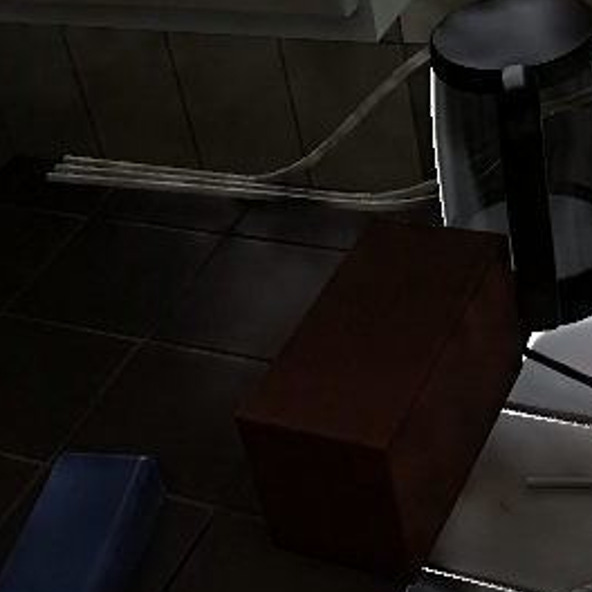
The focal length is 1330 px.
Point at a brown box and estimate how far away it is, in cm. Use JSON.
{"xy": [328, 451], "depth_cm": 84.5}
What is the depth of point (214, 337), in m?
1.149
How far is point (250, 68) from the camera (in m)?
1.247
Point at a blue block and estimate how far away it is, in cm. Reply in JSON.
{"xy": [61, 570], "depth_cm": 90.8}
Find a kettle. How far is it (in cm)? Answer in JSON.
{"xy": [563, 158], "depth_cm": 98.4}
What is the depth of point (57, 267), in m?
1.283
